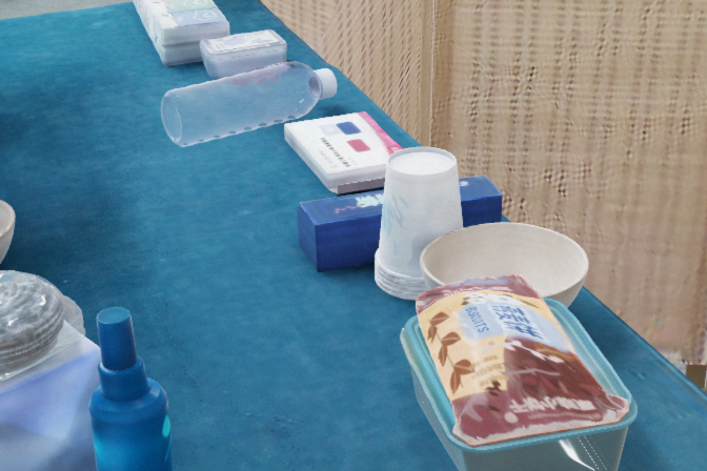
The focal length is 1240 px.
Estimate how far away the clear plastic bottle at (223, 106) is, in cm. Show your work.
Physical size ≈ 16.4 cm
Edges: (163, 122), (321, 82)
Size in the image = √((321 - 163)² + (122 - 82)²) = 163 px
Distance = focal length × physical size / size in the image = 1240 × 16.4 / 163 = 124.8 cm
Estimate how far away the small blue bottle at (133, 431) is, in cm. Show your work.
Physical size ≈ 4.1 cm
Edges: (92, 435), (170, 428)
Size in the image = √((170 - 92)² + (435 - 428)²) = 78 px
Distance = focal length × physical size / size in the image = 1240 × 4.1 / 78 = 65.2 cm
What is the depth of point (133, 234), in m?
1.049
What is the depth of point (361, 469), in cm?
76.5
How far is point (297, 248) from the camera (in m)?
1.024
